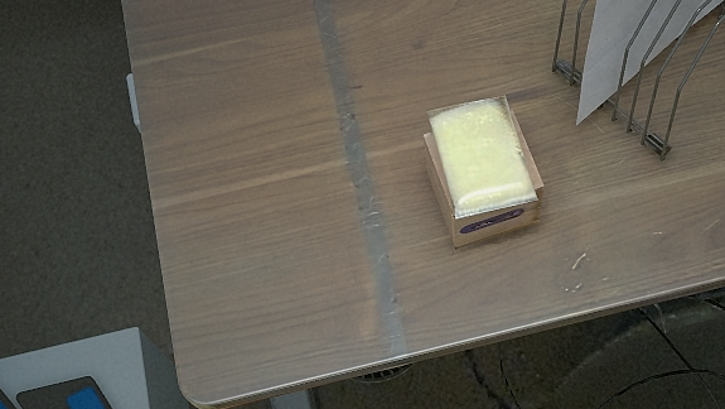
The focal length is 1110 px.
[request] Is point (301, 30) or is point (33, 255) the farther one from the camera?
[reply] Point (33, 255).
[request] Please compare point (23, 44) and point (203, 8) and say which is nearer to the camera.
[reply] Point (203, 8).
[request] Of point (48, 179) and the dark wire file holder at (662, 150), which sits deeper in the scene?
[reply] Point (48, 179).
